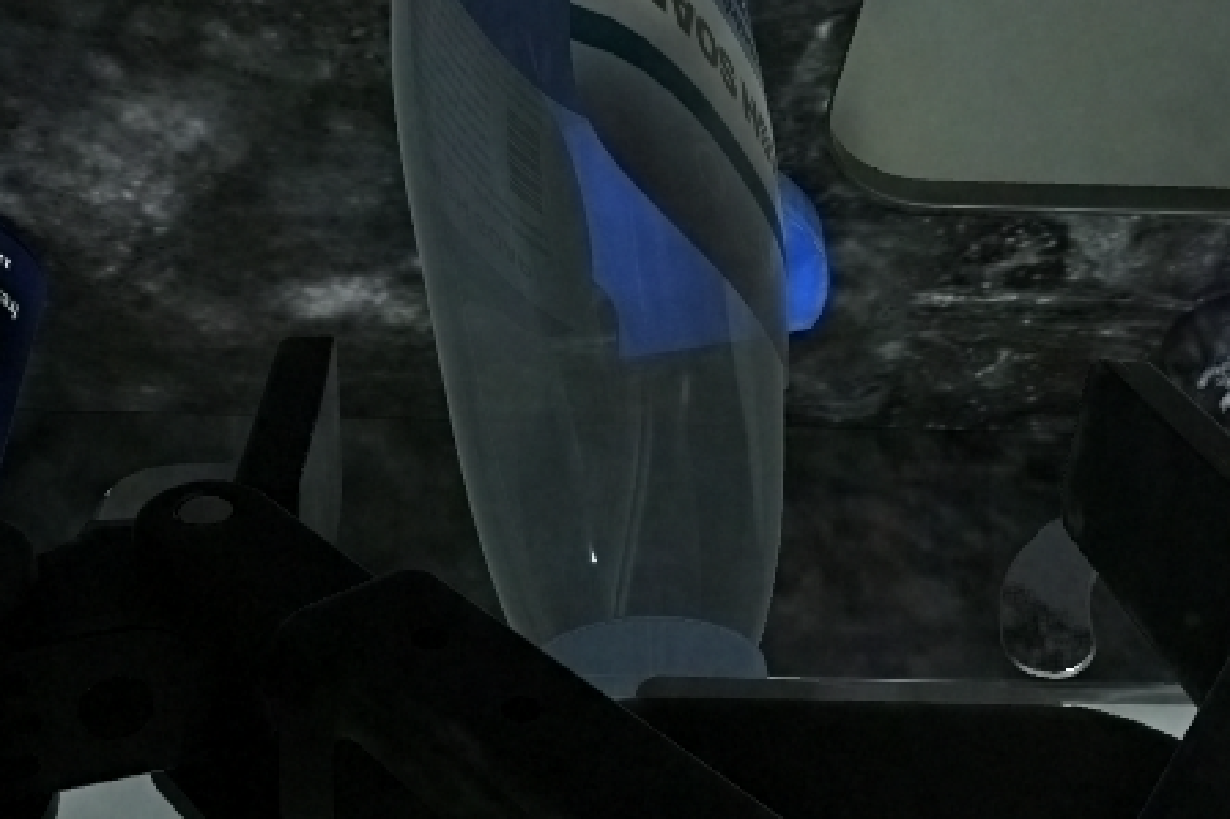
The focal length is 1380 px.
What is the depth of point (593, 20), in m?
0.21
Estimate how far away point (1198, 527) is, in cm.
13.3
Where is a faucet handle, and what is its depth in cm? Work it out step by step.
Pixel: (1031, 620)
Edge pixels: (1044, 676), (1050, 523)
Size in pixels = sqrt((1050 - 1044)**2 + (676 - 523)**2) = 153 px
Real size ~ 5.2 cm
Depth = focal length * real size / size in pixels = 1380 * 5.2 / 153 = 46.9 cm
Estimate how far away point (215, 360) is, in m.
0.49
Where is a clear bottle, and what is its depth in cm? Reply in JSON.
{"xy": [658, 535], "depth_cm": 17.6}
